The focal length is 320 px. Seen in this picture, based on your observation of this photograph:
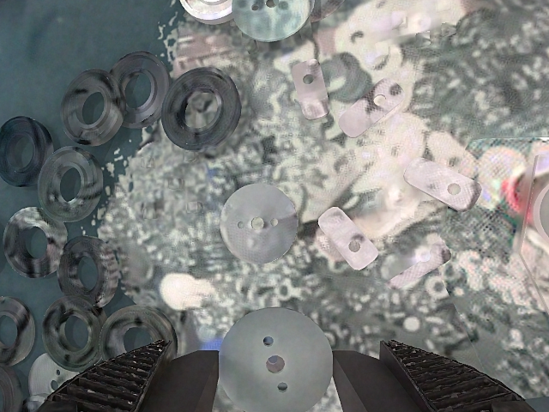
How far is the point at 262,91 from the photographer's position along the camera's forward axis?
186 mm

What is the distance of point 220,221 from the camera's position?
182mm

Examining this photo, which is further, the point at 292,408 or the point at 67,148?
the point at 67,148

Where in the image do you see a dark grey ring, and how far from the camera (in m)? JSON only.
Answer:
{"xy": [217, 77], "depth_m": 0.183}

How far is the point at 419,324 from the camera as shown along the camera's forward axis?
15.6 centimetres

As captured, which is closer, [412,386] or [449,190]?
[412,386]

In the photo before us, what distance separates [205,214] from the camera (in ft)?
0.620

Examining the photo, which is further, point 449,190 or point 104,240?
point 104,240

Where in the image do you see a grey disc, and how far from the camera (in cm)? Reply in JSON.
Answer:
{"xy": [308, 355], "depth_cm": 12.1}

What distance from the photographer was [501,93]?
6.14 inches

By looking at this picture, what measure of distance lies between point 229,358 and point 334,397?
0.075 metres

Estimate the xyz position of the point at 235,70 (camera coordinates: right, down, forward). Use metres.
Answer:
(-0.023, -0.078, 0.191)

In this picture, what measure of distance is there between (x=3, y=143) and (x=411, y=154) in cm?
26.3

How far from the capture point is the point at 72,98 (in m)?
0.209

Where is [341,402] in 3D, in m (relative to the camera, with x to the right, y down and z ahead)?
(0.023, 0.066, 0.107)

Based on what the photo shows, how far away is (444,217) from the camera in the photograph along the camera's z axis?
0.157 m

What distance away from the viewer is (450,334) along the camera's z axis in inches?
6.00

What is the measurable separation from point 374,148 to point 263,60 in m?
0.080

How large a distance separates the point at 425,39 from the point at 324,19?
0.175 feet
